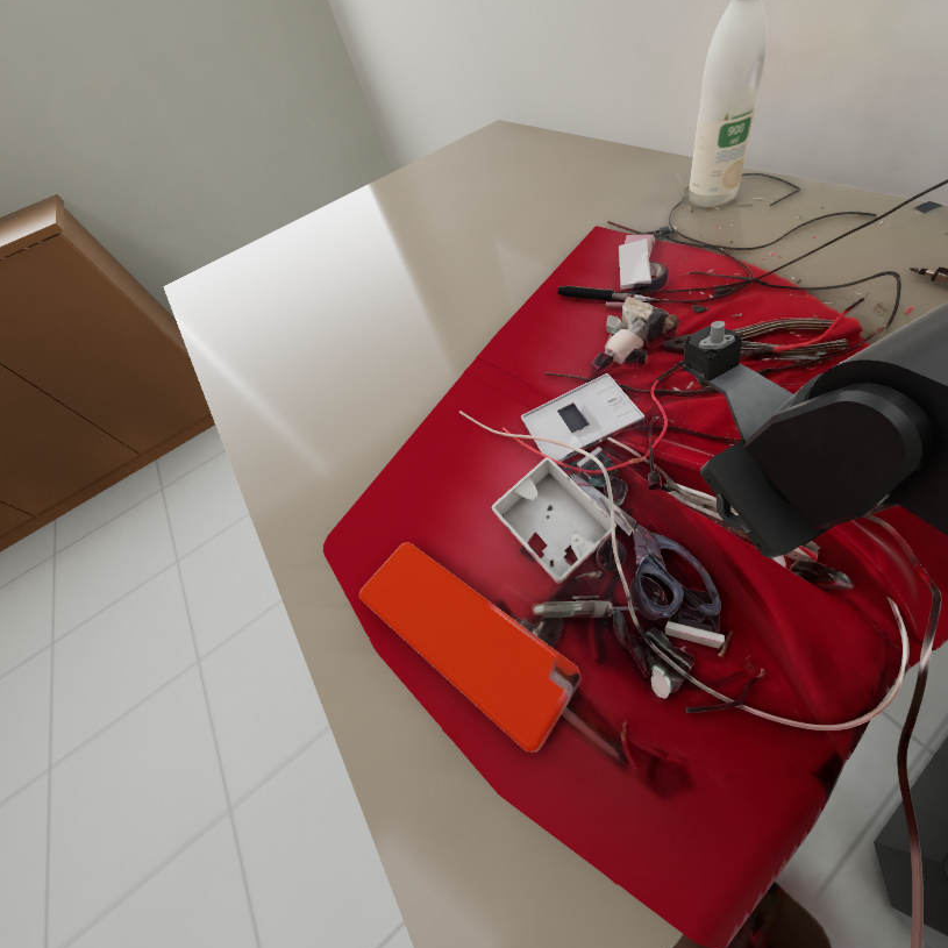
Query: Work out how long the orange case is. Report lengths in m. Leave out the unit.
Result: 0.226
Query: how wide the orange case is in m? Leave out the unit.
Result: 0.074
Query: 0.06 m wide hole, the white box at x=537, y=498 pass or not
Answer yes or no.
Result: no
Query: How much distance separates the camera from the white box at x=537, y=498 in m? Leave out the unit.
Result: 0.448
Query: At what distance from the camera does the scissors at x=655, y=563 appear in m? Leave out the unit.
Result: 0.394
